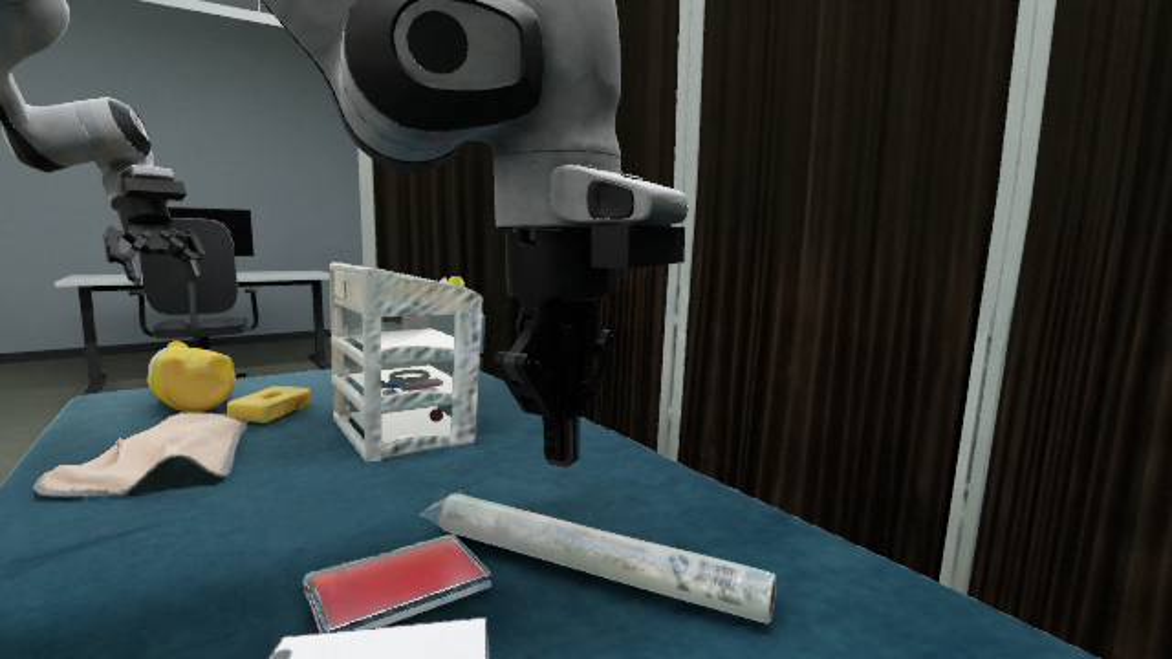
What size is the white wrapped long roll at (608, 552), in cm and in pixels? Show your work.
True size: about 31.1 cm
Edge pixels: (432, 503), (774, 599)
Size in the image = sqrt((774 - 432)^2 + (599 - 503)^2) = 355 px
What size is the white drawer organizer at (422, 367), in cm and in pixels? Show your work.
True size: about 23.3 cm
Edge pixels: (407, 274), (407, 453)
Size in the image = 453 - 274 = 179 px
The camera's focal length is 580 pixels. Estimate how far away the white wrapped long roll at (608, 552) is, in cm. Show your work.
Depth = focal length * true size / size in the image = 580 * 31.1 / 355 = 50.8 cm
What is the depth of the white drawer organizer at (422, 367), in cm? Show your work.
Depth = focal length * true size / size in the image = 580 * 23.3 / 179 = 75.5 cm
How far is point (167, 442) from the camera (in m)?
0.74
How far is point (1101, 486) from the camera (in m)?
0.56
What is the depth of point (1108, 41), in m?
0.59
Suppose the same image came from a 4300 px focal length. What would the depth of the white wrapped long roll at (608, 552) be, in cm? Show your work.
Depth = focal length * true size / size in the image = 4300 * 31.1 / 355 = 376.7 cm
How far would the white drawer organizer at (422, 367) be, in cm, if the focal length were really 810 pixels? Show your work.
Depth = focal length * true size / size in the image = 810 * 23.3 / 179 = 105.4 cm
